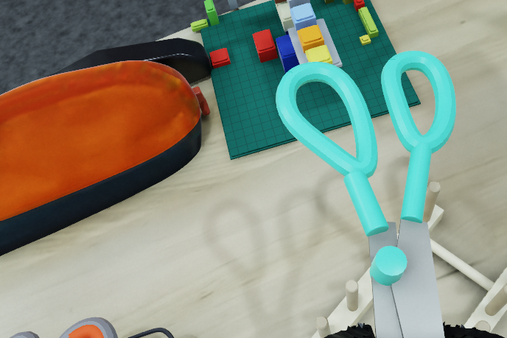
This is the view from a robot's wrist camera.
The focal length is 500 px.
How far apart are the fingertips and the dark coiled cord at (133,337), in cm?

about 17.4cm

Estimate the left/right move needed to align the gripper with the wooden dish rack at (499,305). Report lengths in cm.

right 7.6cm

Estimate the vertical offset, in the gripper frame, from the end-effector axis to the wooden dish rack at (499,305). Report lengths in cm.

down 5.0cm

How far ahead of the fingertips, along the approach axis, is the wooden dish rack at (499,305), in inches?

about 3.2in

